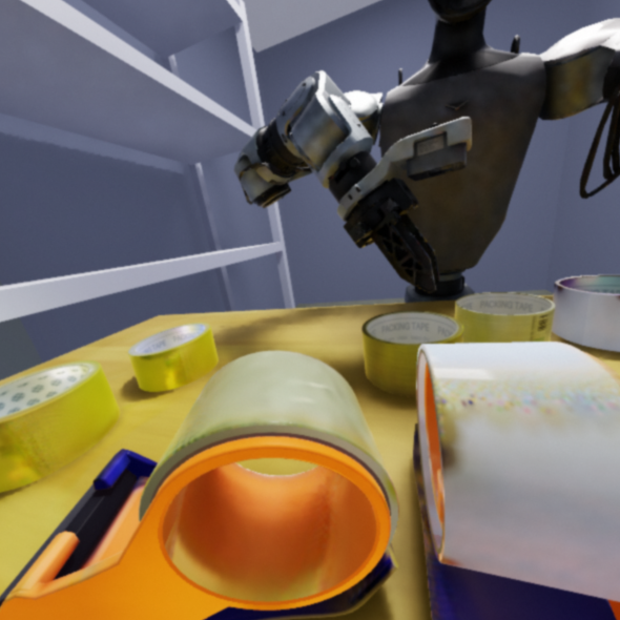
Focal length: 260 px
extra depth of the yellow tape roll at pixel (24, 418) over the tan roll at pixel (284, 383) (millimeters): 76
depth margin the spot at (570, 332) over the spot at (530, 441) (millimeters): 182
the white roll at pixel (563, 434) depth estimate (millimeters): 71
the spot at (524, 566) depth value (millimeters): 73
nearer to lens (the spot at (427, 141) / the spot at (554, 409)): spot at (554, 409)
distance from camera to the spot at (373, 484) (millimeters): 77
the tan roll at pixel (284, 383) ↔ the yellow tape roll at pixel (24, 418) distance (millimeters): 206
measured distance the white roll at pixel (563, 434) to the spot at (524, 566) (millimeters): 40
